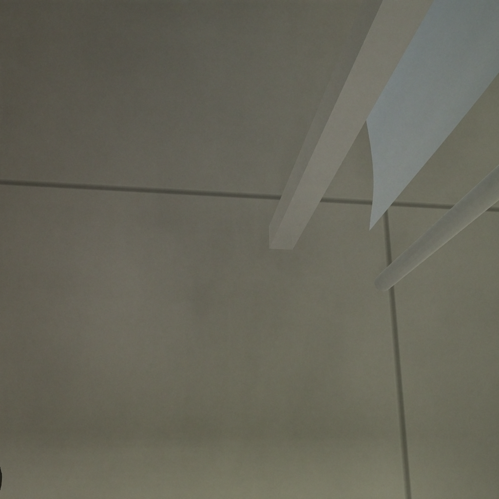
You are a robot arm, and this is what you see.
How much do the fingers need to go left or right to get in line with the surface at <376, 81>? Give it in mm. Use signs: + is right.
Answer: 83
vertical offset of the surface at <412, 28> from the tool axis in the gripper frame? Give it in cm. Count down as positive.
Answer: -3.9
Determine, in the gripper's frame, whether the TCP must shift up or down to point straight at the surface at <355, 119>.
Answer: down
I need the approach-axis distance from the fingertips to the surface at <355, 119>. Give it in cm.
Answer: 39.2
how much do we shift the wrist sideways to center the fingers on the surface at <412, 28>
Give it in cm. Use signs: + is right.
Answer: 9.5
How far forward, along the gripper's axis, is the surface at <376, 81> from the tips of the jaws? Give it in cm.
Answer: 35.8
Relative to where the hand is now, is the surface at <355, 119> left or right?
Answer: right
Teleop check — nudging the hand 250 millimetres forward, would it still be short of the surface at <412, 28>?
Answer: Yes
